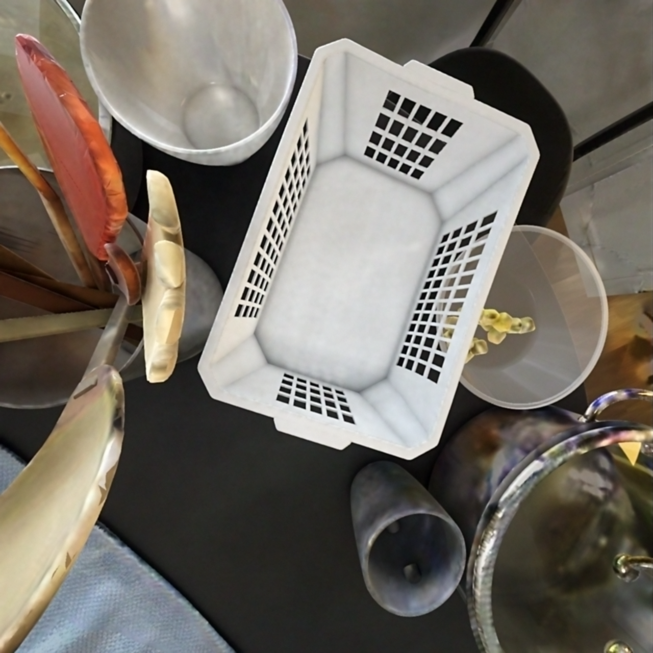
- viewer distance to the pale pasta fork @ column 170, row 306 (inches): 2.3
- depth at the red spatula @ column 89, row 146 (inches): 3.6
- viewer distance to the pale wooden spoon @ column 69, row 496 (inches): 3.6
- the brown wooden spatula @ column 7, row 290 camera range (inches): 6.5
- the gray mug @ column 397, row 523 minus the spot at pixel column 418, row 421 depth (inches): 2.9
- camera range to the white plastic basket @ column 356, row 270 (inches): 12.4
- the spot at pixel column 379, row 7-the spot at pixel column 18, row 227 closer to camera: spot at pixel column 18, row 227
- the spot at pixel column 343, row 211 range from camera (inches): 12.2
